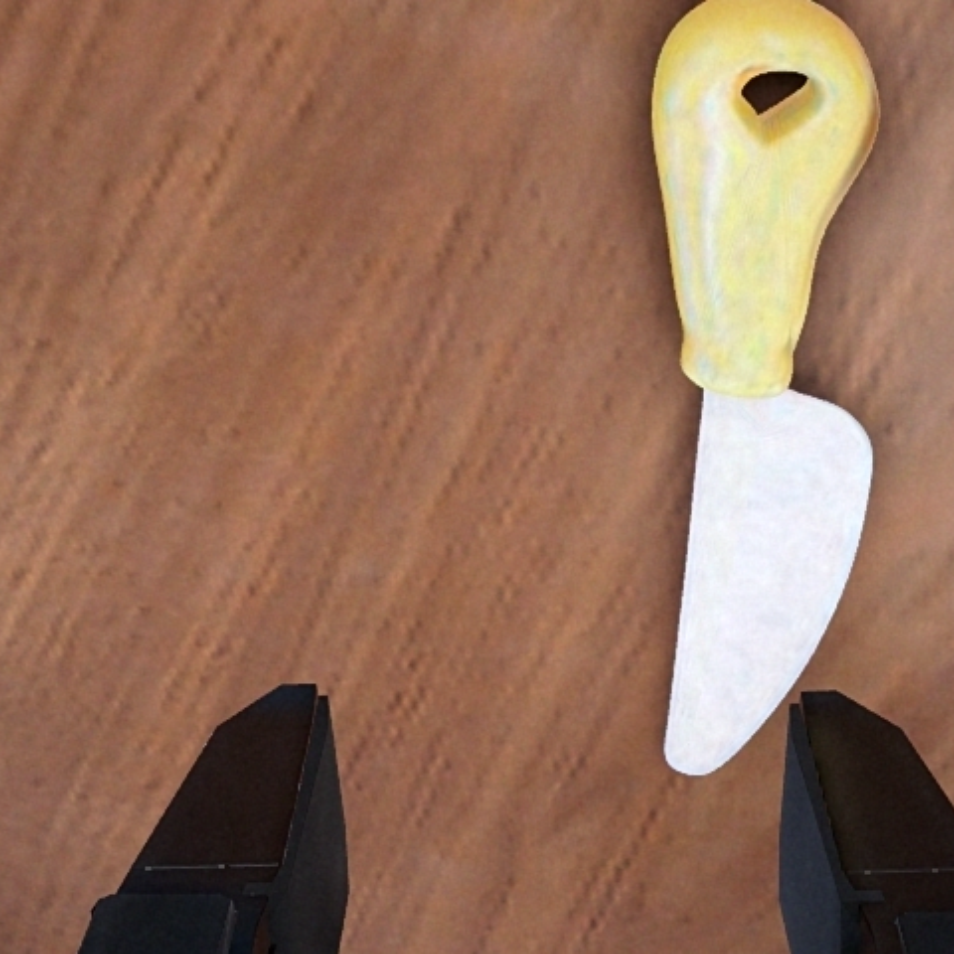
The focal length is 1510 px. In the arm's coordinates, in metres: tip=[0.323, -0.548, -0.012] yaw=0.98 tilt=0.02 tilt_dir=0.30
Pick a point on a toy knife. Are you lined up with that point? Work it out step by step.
Toy knife: at (774, 207)
Where the gripper would land: (559, 496)
Gap right in the picture ≈ 0.028 m
Gap up in the picture ≈ 0.049 m
Picture right, in the arm's axes = (cos(yaw), sin(yaw)) = (cos(0.98), sin(0.98)) = (0.557, 0.830)
Picture up, in the arm's axes = (-sin(yaw), cos(yaw)) = (-0.830, 0.557)
Move = gap right × picture right + gap up × picture up = 0.028 × (0.557, 0.830) + 0.049 × (-0.830, 0.557) = (-0.025, 0.051) m
New position = tip + move = (0.323, -0.548) + (-0.025, 0.051) = (0.298, -0.497) m
Distance to move = √((-0.025)² + 0.051²) = 0.057 m
Lined up (within 0.02 m)? 0.057 ≥ 0.02, so no
